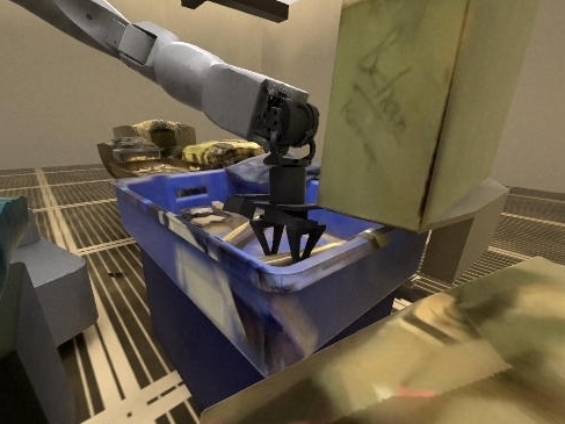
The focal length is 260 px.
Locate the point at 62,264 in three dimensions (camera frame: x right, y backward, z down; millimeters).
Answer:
(-601, -614, 142)

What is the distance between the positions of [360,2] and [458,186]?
23.9 cm

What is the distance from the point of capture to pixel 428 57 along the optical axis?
232 millimetres

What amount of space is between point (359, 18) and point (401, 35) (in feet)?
0.16

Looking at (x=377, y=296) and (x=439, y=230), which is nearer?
(x=439, y=230)

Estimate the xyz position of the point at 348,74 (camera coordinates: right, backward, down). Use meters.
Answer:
(0.064, -0.280, -0.138)

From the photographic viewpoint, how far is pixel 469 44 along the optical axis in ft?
0.78

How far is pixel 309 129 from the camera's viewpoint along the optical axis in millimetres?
385

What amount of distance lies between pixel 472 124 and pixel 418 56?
0.457ft

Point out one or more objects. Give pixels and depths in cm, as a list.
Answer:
- green rectangular block [434,24]: 22.6 cm

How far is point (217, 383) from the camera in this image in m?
0.44

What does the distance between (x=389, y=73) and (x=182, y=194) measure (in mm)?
629

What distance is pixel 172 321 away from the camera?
0.57 meters

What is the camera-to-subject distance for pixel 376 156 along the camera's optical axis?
275 mm

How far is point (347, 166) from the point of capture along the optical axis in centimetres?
29.9

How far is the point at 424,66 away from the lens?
235 millimetres

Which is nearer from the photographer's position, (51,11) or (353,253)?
(353,253)

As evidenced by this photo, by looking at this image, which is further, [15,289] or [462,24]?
[15,289]
